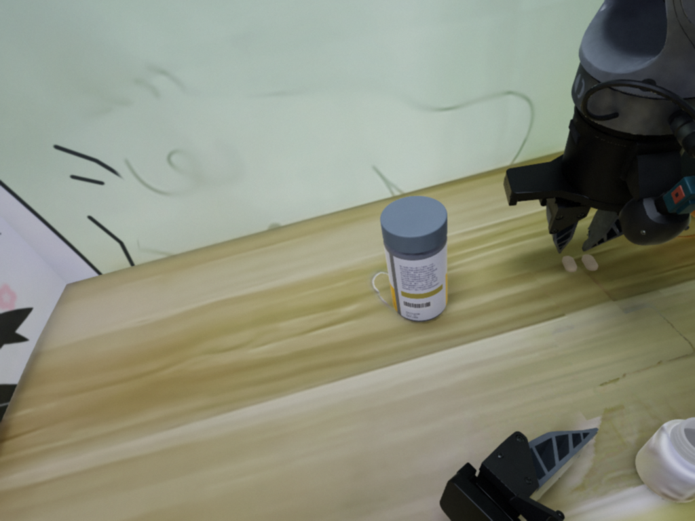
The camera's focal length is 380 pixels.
I want to know how far the bottle at [415, 298] is from the camera. Give it in centimeters. ~33 cm.
I want to know how far the spot at [421, 245] is from the camera. Give it in centimeters. ~29 cm.
I want to know how far the grey screw cap at [415, 232] is from the camera. Give it in centimeters. ~28 cm.
I want to know how far the spot at [681, 5] is from the camera. Give it in centimeters. ~15 cm.
I want to know how far the spot at [34, 136] is from the camera. Give it in centimeters. ~37 cm.
